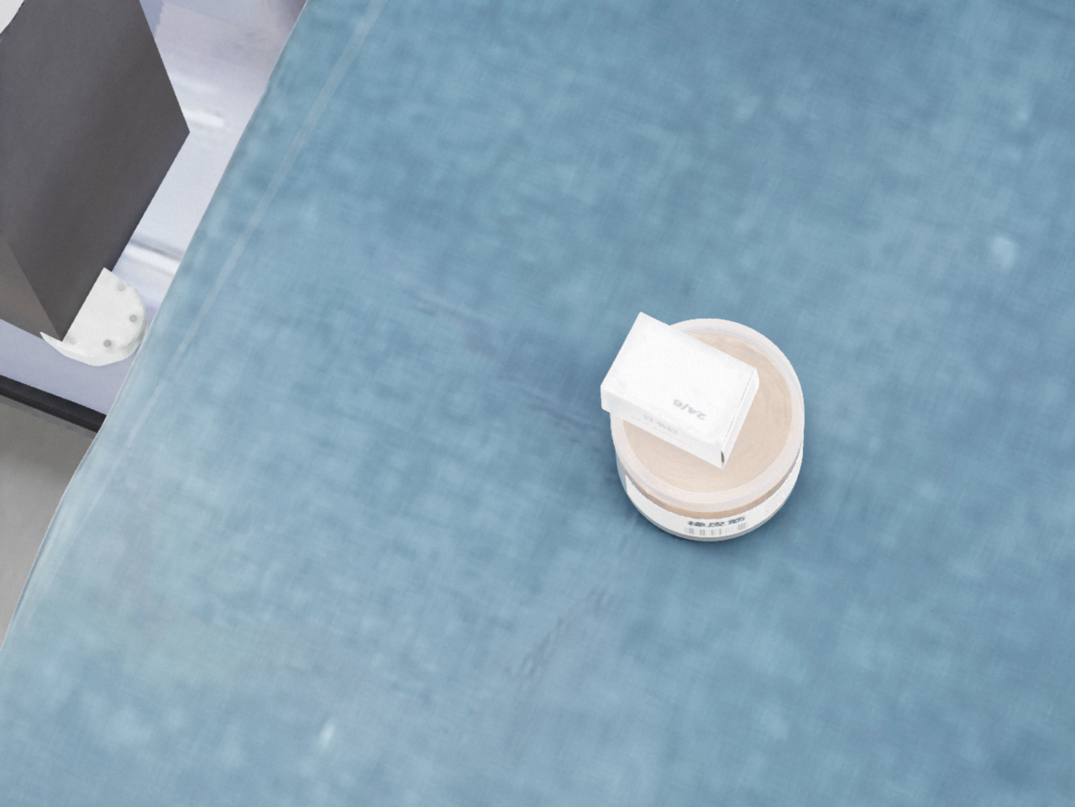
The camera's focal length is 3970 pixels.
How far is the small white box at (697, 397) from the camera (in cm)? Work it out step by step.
Real span ≈ 6.0 cm
Opposite edges: (616, 356), (743, 421)
Apparent span = sqrt((743 - 616)^2 + (421 - 356)^2) = 143 px
Distance = focal length * real span / apparent span = 3970 * 6.0 / 143 = 166.6 cm
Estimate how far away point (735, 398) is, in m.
1.664
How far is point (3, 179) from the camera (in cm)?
192.5
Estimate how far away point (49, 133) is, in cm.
195.7
